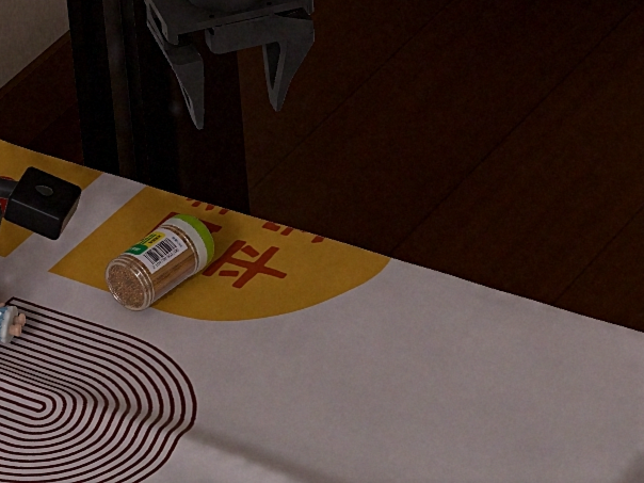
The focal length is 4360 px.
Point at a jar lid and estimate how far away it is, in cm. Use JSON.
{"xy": [207, 245], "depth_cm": 313.2}
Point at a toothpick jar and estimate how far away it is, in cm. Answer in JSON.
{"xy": [156, 258], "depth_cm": 310.5}
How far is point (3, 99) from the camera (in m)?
4.634
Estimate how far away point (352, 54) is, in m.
4.791
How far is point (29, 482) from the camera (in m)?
2.961
